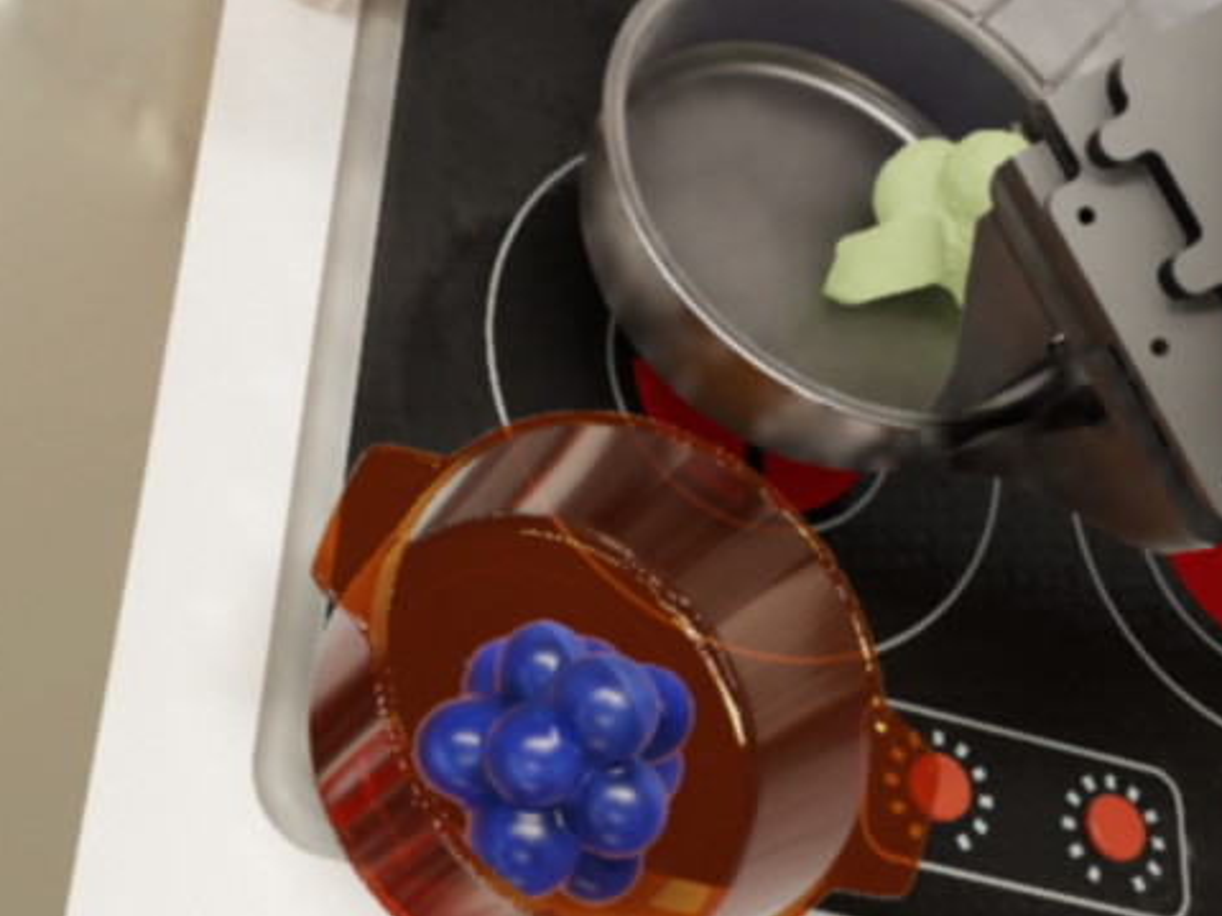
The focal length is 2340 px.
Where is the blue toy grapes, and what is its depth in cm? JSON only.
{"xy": [575, 787], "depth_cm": 35.5}
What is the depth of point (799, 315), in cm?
41.4
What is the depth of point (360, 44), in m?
0.435
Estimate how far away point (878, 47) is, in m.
0.436
